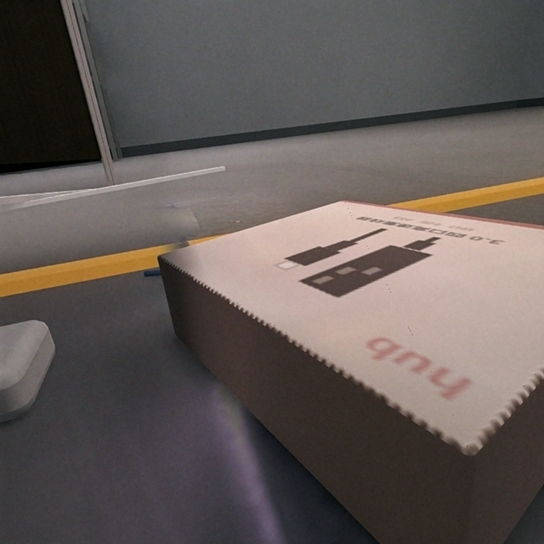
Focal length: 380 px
Question: Ranking pixel (418, 377) and pixel (38, 334) by distance from the camera, which comes out farther?
Answer: That's pixel (38, 334).

Question: Okay, how far behind pixel (511, 474) does pixel (385, 241) sit?
Answer: Pixel (385, 241) is 115 mm farther back.

Question: Depth of pixel (228, 326) from the viewer?
Answer: Looks like 173 mm.

Question: How much is the distance from pixel (418, 377) to pixel (228, 326)?
Answer: It comes to 92 mm.

Question: Assess if pixel (387, 526) is at a larger distance from the camera than pixel (79, 71). Return a boolean.
Answer: False

Question: Judging from the image, how far is pixel (511, 474) from pixel (387, 526)?
Answer: Just about 40 mm.

Question: I want to know how far pixel (385, 241) is from pixel (79, 71).
Answer: My estimate is 1085 mm.

